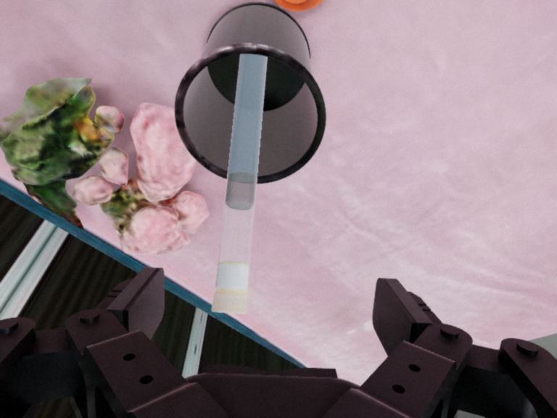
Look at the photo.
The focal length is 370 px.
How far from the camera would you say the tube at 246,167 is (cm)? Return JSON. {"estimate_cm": 22.8}
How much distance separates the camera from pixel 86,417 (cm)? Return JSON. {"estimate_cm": 9.2}
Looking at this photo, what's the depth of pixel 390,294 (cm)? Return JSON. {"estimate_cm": 13.2}
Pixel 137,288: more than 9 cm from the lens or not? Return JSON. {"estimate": true}
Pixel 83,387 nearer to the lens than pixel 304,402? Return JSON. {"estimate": false}
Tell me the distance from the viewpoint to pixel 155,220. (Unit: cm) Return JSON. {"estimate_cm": 33.6}
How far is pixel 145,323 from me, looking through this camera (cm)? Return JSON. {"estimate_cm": 12.6}
